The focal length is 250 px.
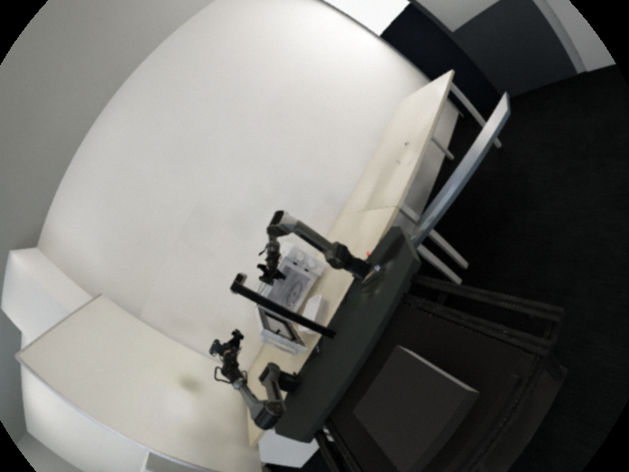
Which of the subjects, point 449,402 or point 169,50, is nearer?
point 449,402

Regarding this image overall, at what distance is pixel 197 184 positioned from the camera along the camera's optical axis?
4.895ft

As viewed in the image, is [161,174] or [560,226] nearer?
[560,226]

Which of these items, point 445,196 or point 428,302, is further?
point 445,196

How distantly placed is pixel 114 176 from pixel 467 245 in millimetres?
2535

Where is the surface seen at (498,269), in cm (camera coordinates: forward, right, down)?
(116.4, 109.6, 18.9)

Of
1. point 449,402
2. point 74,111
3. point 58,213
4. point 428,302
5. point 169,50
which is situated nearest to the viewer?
point 449,402

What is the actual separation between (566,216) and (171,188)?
2438 mm

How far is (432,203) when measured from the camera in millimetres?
1098

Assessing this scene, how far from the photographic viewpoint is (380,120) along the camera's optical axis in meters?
1.906

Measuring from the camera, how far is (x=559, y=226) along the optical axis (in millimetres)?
874

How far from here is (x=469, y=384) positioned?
0.400 m

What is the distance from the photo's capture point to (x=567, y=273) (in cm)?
73.8

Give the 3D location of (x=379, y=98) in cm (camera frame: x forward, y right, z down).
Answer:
(190.4, 58.3, -122.3)

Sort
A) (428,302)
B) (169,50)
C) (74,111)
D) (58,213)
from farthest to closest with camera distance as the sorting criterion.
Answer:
1. (169,50)
2. (58,213)
3. (74,111)
4. (428,302)

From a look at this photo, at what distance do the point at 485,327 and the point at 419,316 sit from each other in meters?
0.228

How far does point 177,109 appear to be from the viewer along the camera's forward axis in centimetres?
141.4

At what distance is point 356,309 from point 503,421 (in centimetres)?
67.8

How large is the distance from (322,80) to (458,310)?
1.962 m

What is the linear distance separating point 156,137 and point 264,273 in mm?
1249

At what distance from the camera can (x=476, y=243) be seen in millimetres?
1424

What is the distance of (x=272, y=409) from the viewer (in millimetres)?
631

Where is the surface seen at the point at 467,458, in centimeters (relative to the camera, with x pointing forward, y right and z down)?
(39.8, 45.1, 64.0)
